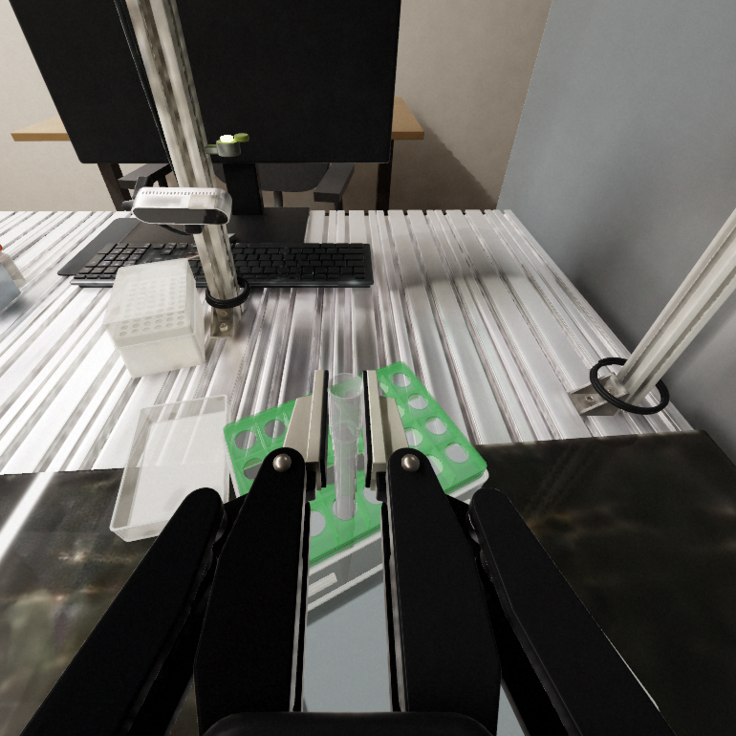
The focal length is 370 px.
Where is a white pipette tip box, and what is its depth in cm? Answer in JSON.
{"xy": [154, 316], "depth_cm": 37.8}
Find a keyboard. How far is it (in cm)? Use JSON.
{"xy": [297, 267], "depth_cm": 56.0}
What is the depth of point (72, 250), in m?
0.663
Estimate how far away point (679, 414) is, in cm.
38.1
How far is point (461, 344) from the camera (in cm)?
46.2
